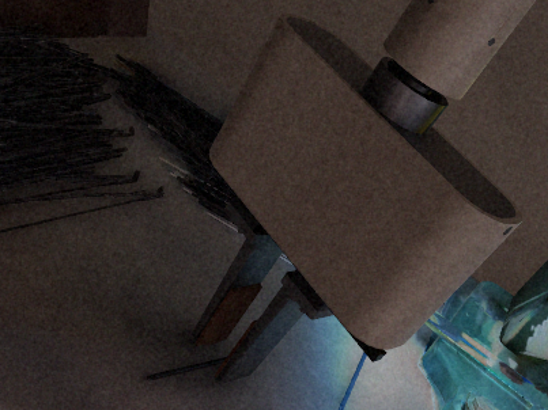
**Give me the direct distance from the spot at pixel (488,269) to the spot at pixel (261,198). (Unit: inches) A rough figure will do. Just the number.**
45

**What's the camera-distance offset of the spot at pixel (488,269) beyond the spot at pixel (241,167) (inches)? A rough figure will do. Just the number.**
41

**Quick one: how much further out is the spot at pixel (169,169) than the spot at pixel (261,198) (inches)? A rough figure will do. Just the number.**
8

